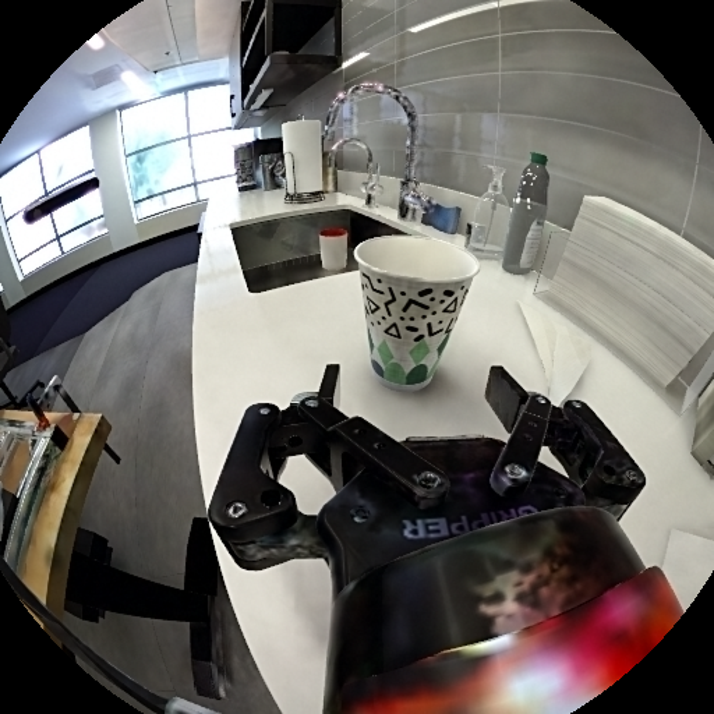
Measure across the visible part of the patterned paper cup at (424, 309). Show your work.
Real span ~ 7.2 cm
Edge pixels: (365, 318), (464, 303)
Span in pixels = sqrt((464 - 365)**2 + (318 - 303)**2) = 100 px
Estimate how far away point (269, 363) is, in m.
0.271
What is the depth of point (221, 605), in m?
0.630
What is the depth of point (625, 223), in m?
0.220
